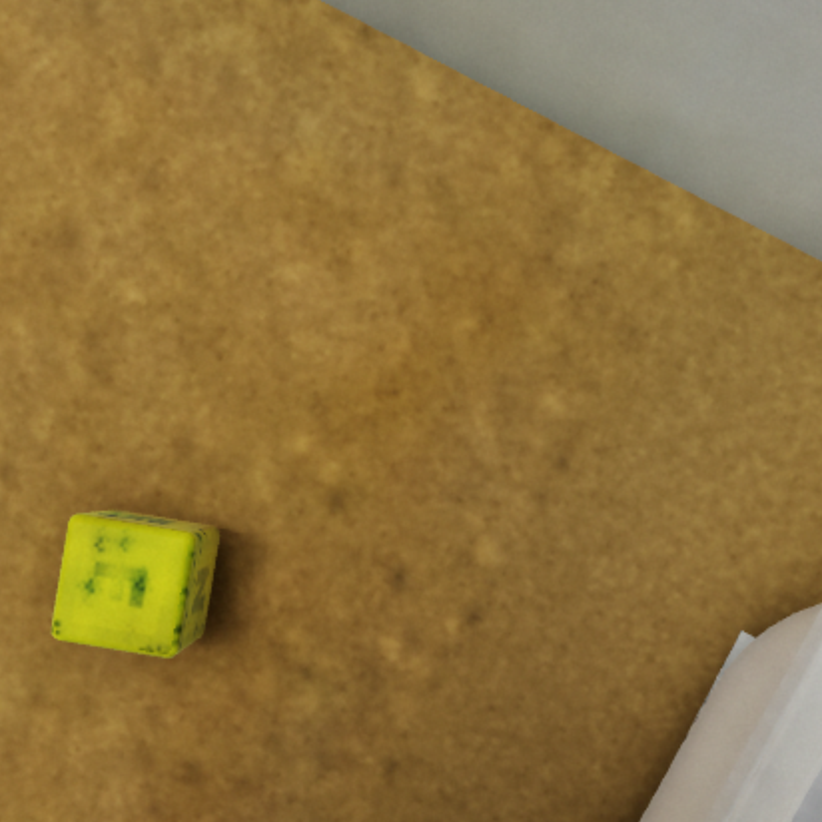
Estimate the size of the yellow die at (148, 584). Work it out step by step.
Physical size ≈ 4.5 cm
Edge pixels: (60, 570), (209, 595)
Size in the image = √((209 - 60)² + (595 - 570)²) = 151 px
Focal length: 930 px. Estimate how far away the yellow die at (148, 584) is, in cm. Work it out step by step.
Depth = focal length · physical size / size in the image = 930 · 4.5 / 151 = 27.7 cm
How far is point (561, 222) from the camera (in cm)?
29.6
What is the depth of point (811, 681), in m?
0.195
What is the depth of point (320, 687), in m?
0.297
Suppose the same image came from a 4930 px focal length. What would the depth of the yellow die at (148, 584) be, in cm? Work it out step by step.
Depth = focal length · physical size / size in the image = 4930 · 4.5 / 151 = 146.9 cm
